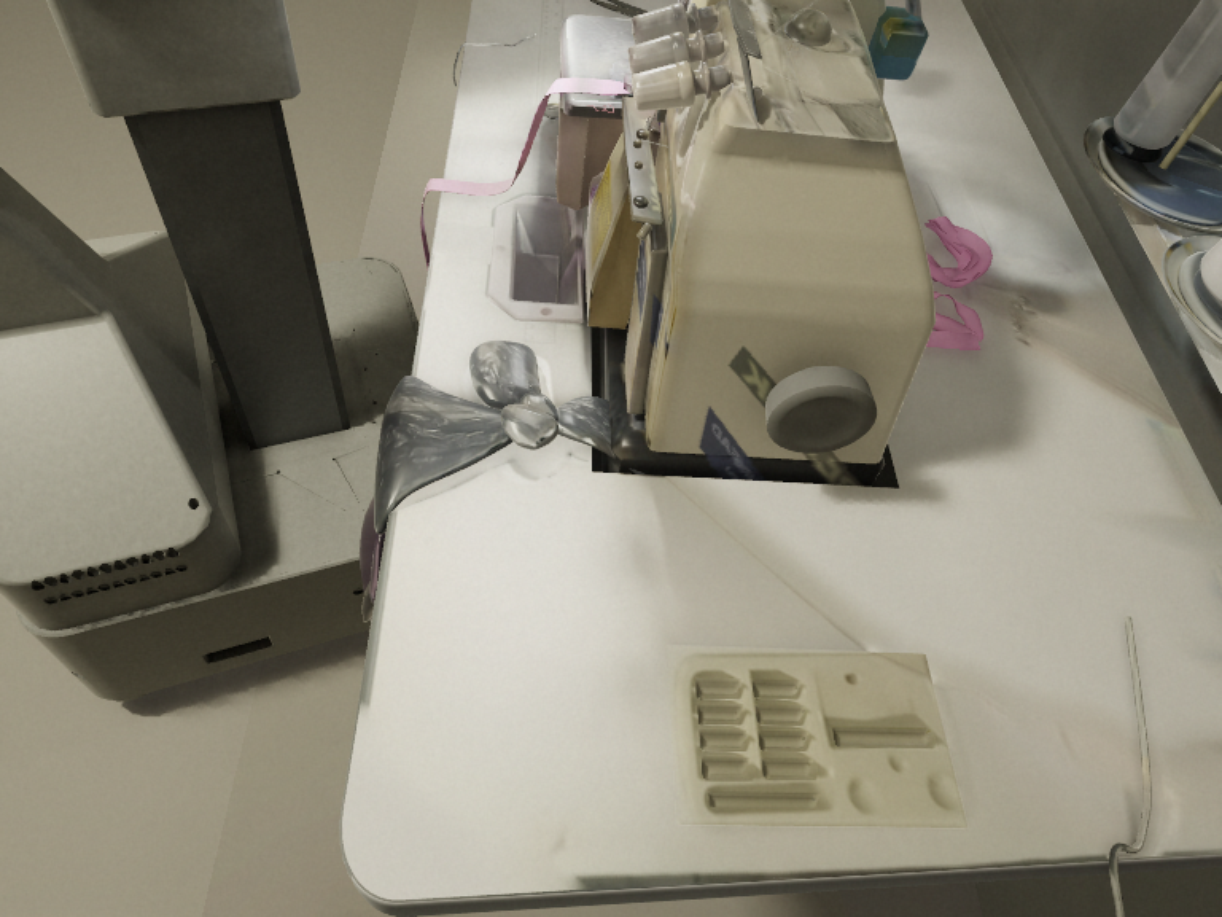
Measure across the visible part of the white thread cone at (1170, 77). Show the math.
True size ≈ 4.0 cm
Edges: (1153, 65), (1201, 100)
Apparent size = √((1201 − 1153)² + (100 − 65)²) = 59 px
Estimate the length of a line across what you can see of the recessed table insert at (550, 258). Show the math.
True size ≈ 7.0 cm
Edges: (491, 257), (583, 260)
Apparent size = √((583 − 491)² + (260 − 257)²) = 92 px
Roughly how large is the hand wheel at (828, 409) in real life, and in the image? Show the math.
True size ≈ 6.1 cm
Edges: (765, 409), (876, 409)
Apparent size = 876 − 765 = 111 px
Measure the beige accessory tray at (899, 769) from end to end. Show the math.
True size ≈ 15.1 cm
Edges: (671, 735), (946, 738)
Apparent size = √((946 − 671)² + (738 − 735)²) = 275 px
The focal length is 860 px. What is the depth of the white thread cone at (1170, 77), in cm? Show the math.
Depth = focal length × true size / apparent size = 860 × 4.0 / 59 = 58.3 cm
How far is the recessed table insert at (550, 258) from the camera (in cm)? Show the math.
Depth = focal length × true size / apparent size = 860 × 7.0 / 92 = 65.4 cm
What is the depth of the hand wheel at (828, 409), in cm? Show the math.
Depth = focal length × true size / apparent size = 860 × 6.1 / 111 = 47.3 cm
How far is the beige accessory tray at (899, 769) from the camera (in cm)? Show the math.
Depth = focal length × true size / apparent size = 860 × 15.1 / 275 = 47.2 cm
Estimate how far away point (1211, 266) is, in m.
0.534
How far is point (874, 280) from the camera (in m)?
0.462
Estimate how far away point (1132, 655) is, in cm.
50.7
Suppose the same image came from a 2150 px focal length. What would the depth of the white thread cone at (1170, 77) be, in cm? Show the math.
Depth = focal length × true size / apparent size = 2150 × 4.0 / 59 = 145.8 cm
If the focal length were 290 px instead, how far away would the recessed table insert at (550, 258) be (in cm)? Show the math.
Depth = focal length × true size / apparent size = 290 × 7.0 / 92 = 22.1 cm
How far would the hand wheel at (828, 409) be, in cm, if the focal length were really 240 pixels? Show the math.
Depth = focal length × true size / apparent size = 240 × 6.1 / 111 = 13.2 cm
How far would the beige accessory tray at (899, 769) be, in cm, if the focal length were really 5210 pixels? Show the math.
Depth = focal length × true size / apparent size = 5210 × 15.1 / 275 = 286.1 cm
